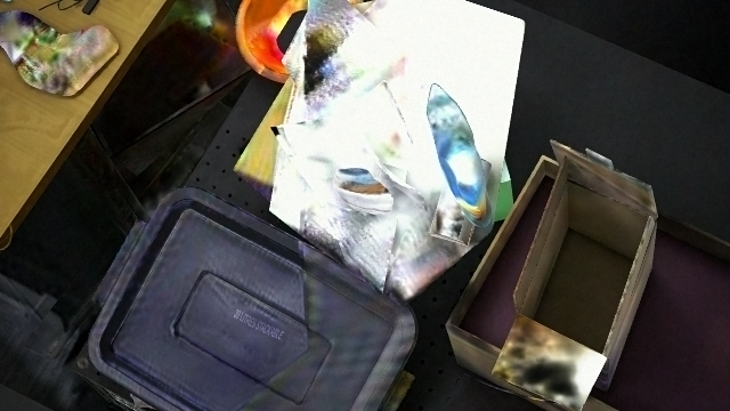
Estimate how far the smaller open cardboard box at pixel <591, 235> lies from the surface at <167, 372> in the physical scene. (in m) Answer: 0.54 metres
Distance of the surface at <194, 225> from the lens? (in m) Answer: 1.90 metres
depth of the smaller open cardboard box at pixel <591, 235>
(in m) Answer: 1.78 metres
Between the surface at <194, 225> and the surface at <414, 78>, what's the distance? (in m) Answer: 0.33 metres
